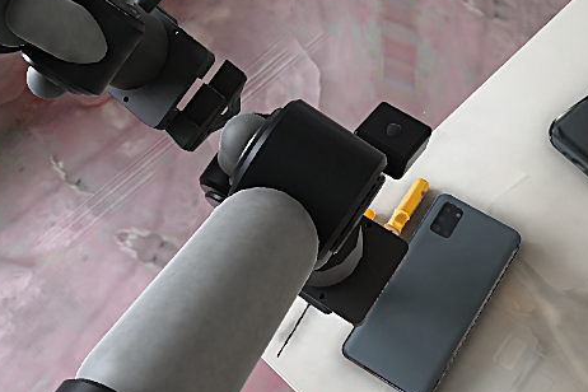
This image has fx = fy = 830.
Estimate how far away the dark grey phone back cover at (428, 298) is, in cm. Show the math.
True size ≈ 15.8 cm
Opposite edges: (382, 376), (481, 211)
Size in the image = √((481 - 382)² + (376 - 211)²) = 192 px
Depth = focal length × true size / size in the image = 830 × 15.8 / 192 = 68.3 cm
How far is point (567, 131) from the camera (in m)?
0.695
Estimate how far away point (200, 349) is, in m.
0.328
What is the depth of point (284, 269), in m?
0.363
